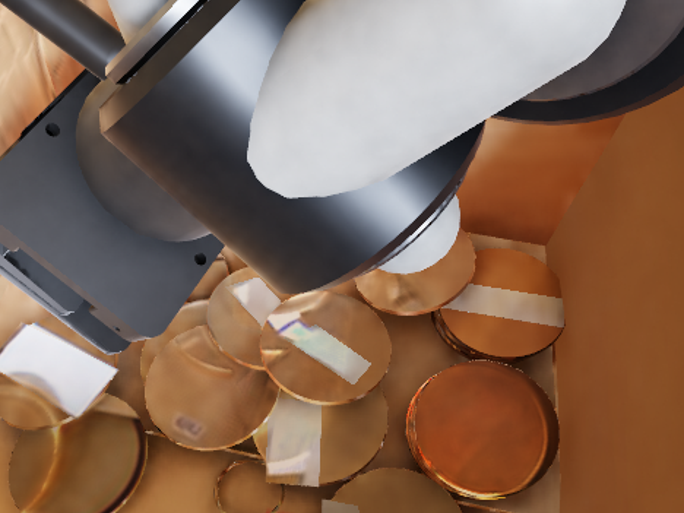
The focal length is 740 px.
### is the spot at x=366, y=38 more distant from the lens than the spot at x=607, y=282
1: No
2: Yes
1

### Could you estimate how far the tan disc near x=222, y=404 is from the camera?
1: 0.27 meters
2: 0.53 meters
1

### How far is the round disc near x=519, y=313 from where the picture was taken?
1: 0.28 meters
2: 0.60 meters
3: 1.25 meters
4: 0.13 meters
1

### the depth at the spot at x=41, y=85?
1: 0.04 meters
2: 0.08 meters
3: 0.16 meters
4: 0.30 meters
4

### Which sits further from the lens, the spot at x=291, y=314 or the spot at x=674, y=275?
1: the spot at x=291, y=314
2: the spot at x=674, y=275
1

### How far is the tan disc near x=222, y=404 located from the round disc near x=519, y=313?
1: 0.47 meters
2: 0.12 meters
3: 0.23 meters
2

